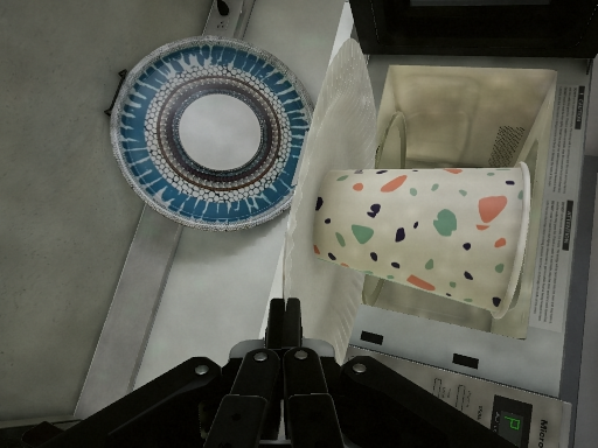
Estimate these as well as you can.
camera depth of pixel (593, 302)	66 cm
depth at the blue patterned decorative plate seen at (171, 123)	88 cm
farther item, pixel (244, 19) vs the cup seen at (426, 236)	Pixel (244, 19)
